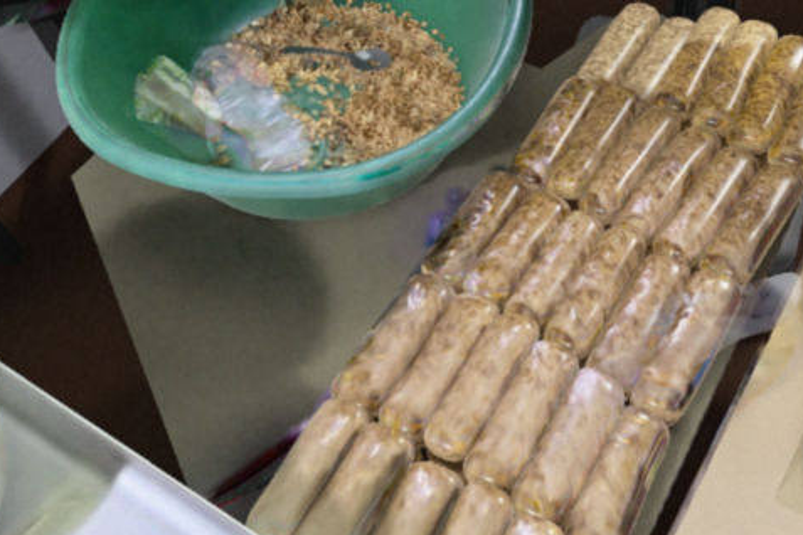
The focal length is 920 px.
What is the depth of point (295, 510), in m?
0.794
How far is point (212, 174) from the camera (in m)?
0.848
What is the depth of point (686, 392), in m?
0.808
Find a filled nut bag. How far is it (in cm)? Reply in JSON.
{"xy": [738, 86], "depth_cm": 96.6}
